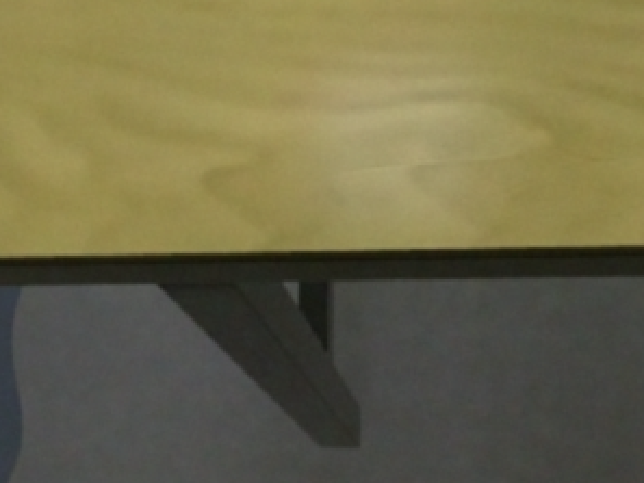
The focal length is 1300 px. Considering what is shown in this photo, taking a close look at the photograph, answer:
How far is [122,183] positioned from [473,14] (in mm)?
86

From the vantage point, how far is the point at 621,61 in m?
0.278

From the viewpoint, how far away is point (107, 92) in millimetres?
291

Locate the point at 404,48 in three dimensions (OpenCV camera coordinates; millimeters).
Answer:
(18, -43, 285)

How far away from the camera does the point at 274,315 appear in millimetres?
597

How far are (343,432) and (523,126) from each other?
2.139 ft

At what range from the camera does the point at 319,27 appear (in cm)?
28.9

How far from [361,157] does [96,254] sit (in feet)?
0.201

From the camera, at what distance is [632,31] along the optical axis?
28.0cm

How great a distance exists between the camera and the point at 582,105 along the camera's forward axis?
277 mm

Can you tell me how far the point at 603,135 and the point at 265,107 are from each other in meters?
0.073

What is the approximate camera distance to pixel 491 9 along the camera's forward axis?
0.936ft

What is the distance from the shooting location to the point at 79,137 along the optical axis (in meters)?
0.289

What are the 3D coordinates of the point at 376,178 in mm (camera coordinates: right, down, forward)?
(12, -13, 278)

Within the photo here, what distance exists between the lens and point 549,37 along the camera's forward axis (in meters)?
0.282

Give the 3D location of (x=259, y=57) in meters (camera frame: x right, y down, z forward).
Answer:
(-0.014, -0.041, 0.289)
